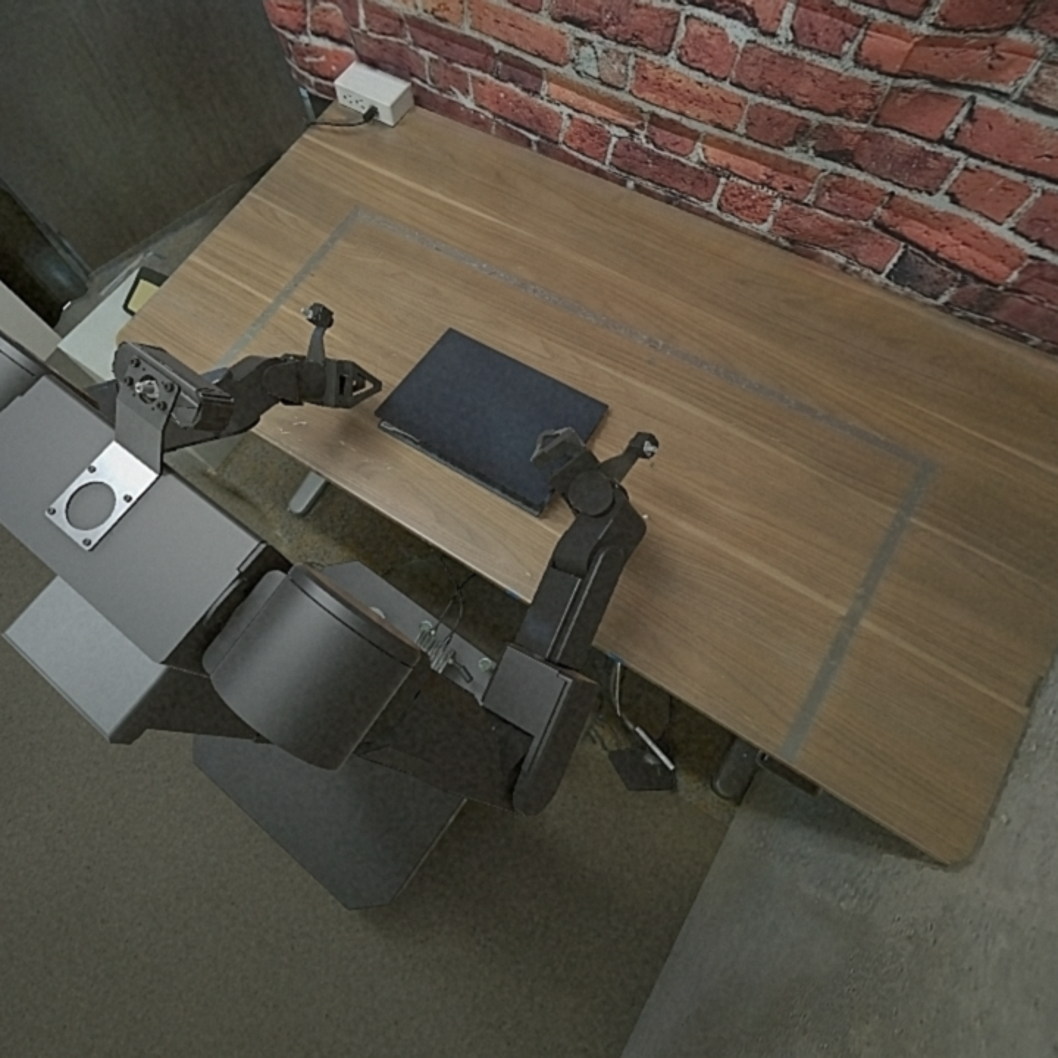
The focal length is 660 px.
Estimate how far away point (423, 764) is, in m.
0.586
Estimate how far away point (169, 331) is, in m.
1.176
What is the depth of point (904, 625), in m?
0.879
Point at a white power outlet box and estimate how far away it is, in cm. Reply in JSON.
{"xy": [388, 109], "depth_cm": 125.3}
